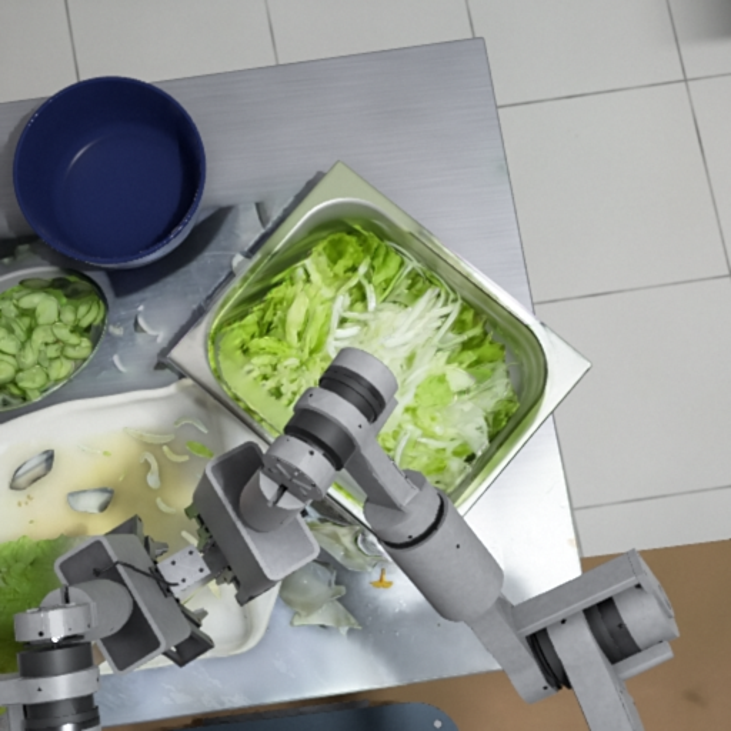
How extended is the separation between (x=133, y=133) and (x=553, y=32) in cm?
116.3

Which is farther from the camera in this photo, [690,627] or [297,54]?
[297,54]

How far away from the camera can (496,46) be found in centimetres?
238.3

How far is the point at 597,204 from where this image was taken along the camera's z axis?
2339mm

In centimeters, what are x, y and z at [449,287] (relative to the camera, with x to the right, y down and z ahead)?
(8.5, -7.9, 136.5)

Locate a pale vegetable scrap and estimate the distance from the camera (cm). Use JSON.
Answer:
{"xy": [344, 544], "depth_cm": 136.6}

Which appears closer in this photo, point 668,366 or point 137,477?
point 137,477

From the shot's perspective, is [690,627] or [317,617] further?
[690,627]

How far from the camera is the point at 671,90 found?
93.25 inches

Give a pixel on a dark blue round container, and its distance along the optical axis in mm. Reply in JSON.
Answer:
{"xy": [79, 187], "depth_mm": 1433}

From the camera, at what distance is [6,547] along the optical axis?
136.2cm

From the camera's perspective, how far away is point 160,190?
56.36 inches

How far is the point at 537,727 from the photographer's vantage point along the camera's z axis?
2.207 metres

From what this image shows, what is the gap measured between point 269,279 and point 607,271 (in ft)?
3.603

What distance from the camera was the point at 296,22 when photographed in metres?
2.392

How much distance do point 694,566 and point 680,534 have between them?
5.6cm

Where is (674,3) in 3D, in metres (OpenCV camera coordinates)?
(0.551, -0.645, 2.392)

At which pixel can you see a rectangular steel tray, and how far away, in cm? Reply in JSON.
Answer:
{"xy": [546, 356], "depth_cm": 130.6}

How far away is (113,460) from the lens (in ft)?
4.544

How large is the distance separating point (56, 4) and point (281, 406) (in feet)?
4.418

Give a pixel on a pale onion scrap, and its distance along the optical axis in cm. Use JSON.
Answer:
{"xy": [304, 598], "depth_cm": 135.9}
